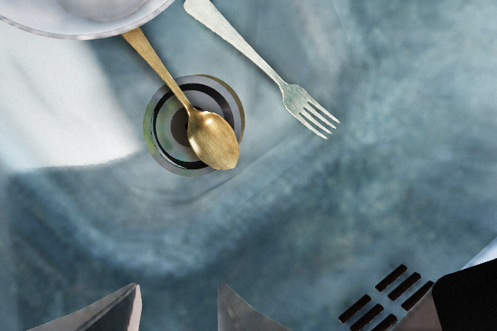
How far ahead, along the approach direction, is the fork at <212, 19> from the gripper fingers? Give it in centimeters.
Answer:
24.0 cm
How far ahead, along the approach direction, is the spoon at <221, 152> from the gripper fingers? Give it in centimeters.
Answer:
20.2 cm
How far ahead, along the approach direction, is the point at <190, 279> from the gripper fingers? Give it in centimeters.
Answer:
11.7 cm
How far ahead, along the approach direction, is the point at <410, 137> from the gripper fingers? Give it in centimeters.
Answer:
16.7 cm
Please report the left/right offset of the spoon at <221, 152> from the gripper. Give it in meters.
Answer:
Right 0.025 m
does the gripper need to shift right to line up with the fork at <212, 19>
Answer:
Yes
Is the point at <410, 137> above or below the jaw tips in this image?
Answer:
Above
